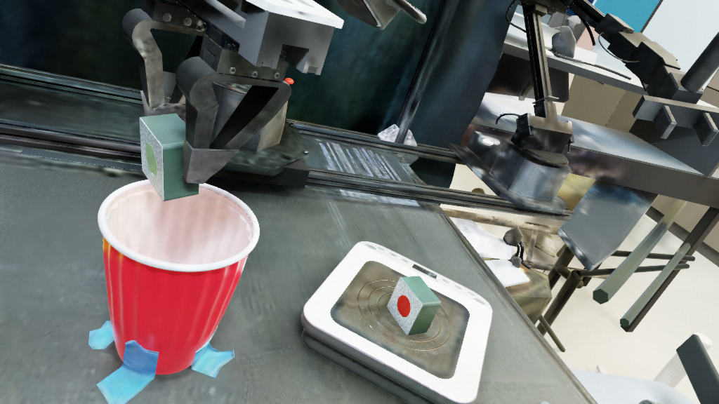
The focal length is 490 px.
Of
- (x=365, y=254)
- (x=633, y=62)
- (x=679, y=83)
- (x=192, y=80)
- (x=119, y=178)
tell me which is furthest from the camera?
(x=633, y=62)

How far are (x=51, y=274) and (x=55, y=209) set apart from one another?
9.5 centimetres

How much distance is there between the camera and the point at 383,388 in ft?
1.313

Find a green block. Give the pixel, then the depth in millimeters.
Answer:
(413, 311), 413 millimeters

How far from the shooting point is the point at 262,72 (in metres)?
0.242

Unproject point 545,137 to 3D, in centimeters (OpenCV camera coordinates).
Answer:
(30.7, -10.6, 81.7)

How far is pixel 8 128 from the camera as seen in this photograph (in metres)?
0.525

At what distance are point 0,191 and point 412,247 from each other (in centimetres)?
43.9

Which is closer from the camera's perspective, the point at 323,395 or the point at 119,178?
the point at 323,395

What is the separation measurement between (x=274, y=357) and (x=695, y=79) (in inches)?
22.22

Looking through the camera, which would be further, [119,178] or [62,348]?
[119,178]

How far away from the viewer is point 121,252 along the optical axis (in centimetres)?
28.2

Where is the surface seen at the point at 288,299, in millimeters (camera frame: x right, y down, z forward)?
(-66, 92, 463)

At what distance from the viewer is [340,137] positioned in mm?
857

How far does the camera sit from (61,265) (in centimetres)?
40.8

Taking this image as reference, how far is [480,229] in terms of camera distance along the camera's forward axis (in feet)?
3.554

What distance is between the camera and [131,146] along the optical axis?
576mm

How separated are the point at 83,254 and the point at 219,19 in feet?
0.979
